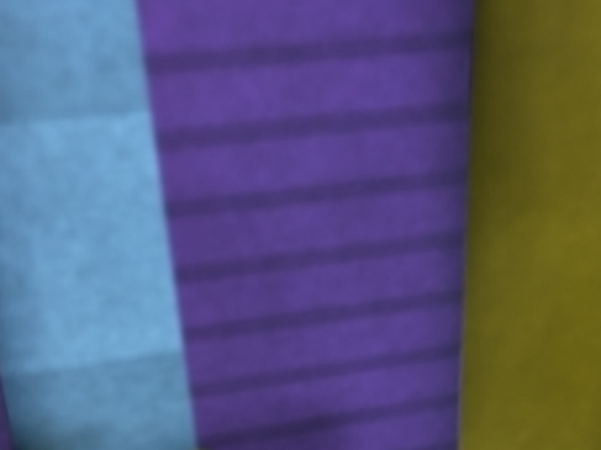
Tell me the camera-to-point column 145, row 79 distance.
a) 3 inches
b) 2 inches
a
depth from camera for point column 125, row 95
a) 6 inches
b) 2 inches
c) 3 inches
c
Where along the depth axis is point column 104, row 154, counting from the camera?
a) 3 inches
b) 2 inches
a
